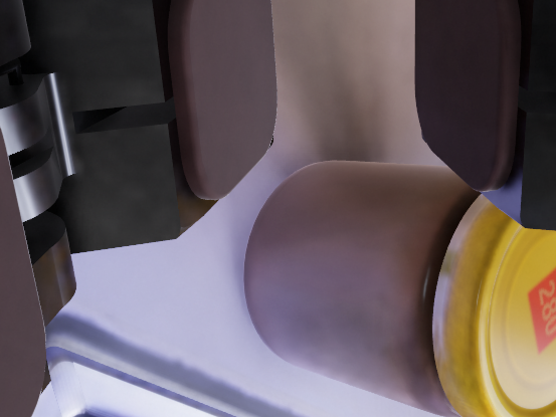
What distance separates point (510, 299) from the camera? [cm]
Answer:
Approximately 20.3 cm
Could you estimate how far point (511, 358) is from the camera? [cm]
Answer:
Approximately 20.6 cm
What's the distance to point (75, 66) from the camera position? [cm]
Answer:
Approximately 10.2 cm
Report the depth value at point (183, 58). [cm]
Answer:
Approximately 10.5 cm
